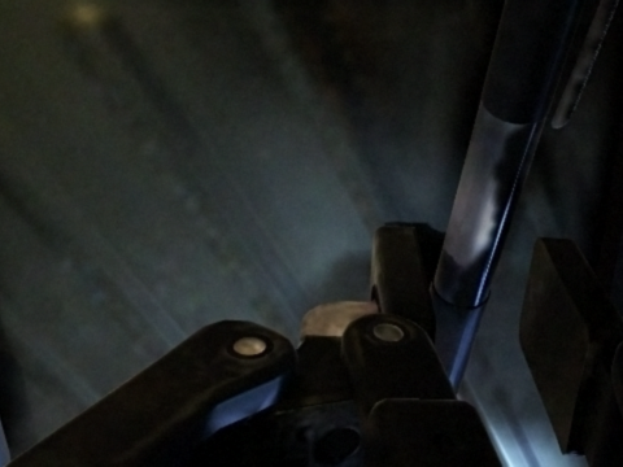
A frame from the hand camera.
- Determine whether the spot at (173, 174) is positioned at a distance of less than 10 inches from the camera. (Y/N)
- Y
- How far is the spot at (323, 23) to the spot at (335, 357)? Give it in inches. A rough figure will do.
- about 2 inches
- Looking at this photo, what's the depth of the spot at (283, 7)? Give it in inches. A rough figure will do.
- about 5 inches
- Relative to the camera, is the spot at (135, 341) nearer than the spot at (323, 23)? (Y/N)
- N
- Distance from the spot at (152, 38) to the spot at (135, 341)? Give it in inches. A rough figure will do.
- about 3 inches
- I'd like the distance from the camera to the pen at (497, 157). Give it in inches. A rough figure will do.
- about 6 inches
